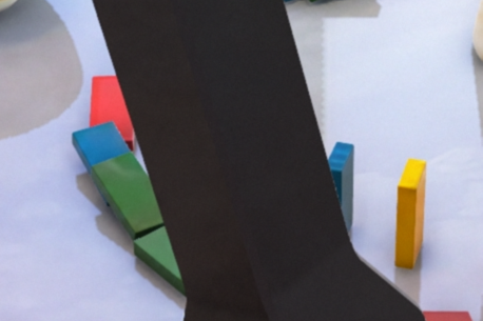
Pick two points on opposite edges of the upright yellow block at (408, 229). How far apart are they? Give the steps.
True size ≈ 4.8 cm
Edges: (407, 268), (412, 158)
Apparent size = sqrt((412 - 407)^2 + (268 - 158)^2) = 110 px
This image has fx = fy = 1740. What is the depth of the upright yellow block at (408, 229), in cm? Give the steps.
Depth = focal length * true size / apparent size = 1740 * 4.8 / 110 = 75.9 cm
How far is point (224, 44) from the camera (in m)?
0.456
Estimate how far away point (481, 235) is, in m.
0.769
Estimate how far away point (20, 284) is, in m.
0.759
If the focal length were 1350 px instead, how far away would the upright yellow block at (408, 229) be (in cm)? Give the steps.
Depth = focal length * true size / apparent size = 1350 * 4.8 / 110 = 58.9 cm
